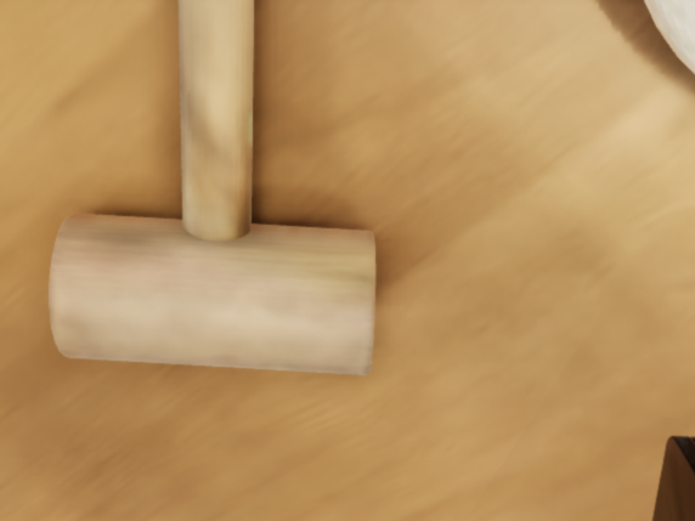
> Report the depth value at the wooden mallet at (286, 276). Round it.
Estimated at 17 cm.
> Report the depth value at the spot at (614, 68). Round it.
Estimated at 18 cm.
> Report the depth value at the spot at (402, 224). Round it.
Estimated at 19 cm.
